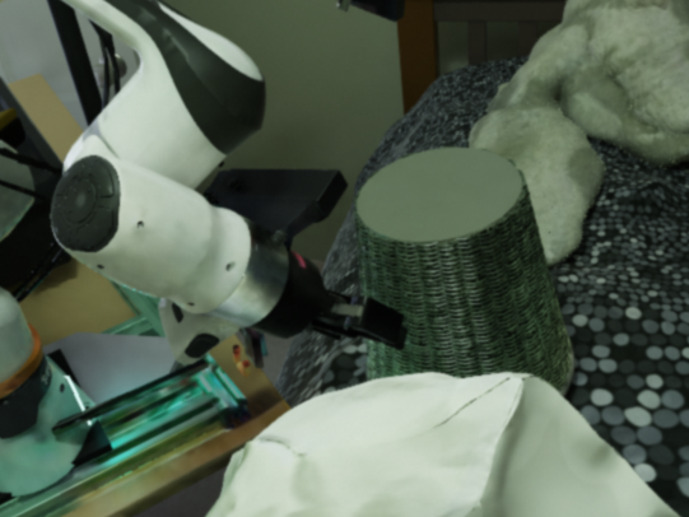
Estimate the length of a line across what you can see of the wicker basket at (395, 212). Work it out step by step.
True span ≈ 21.4 cm
Edge pixels: (360, 282), (547, 267)
Span in the image = √((547 − 360)² + (282 − 267)²) = 188 px
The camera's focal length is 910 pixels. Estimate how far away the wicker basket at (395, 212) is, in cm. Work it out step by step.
Depth = focal length × true span / span in the image = 910 × 21.4 / 188 = 103.6 cm
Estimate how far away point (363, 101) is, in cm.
216.3
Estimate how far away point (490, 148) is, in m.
1.45
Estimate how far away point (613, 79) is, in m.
1.52
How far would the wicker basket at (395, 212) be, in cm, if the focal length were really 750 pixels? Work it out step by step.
Depth = focal length × true span / span in the image = 750 × 21.4 / 188 = 85.4 cm
